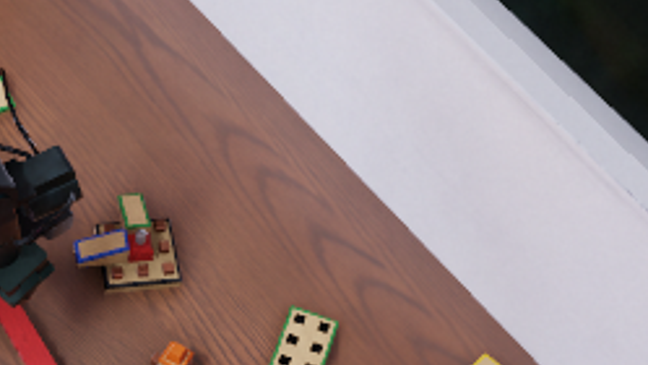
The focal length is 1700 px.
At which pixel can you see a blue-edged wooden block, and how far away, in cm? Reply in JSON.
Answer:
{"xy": [84, 251], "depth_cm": 210.6}

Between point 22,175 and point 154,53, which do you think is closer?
point 22,175

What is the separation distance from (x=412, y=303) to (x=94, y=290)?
1.333 ft

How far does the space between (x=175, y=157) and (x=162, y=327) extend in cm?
26.2

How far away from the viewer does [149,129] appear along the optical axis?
2.28 metres

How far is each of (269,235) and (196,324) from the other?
169 mm

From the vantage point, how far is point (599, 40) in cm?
187.3

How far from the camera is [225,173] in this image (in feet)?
7.40

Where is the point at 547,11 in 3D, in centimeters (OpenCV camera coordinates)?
(25.1, -19.1, 191.8)

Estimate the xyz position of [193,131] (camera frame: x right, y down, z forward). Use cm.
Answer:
(-17.5, -6.8, 228.7)

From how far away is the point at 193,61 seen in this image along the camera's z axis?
2.36 metres

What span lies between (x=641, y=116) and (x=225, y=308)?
23.06 inches

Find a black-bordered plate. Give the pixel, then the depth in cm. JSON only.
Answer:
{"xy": [136, 280], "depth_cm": 211.5}

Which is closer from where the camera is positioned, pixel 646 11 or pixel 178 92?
pixel 646 11

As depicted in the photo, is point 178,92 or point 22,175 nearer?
point 22,175

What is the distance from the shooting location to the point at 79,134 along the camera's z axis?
2.25m

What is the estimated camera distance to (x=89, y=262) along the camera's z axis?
6.910 feet

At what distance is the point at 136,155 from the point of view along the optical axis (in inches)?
88.47

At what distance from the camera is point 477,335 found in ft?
7.14
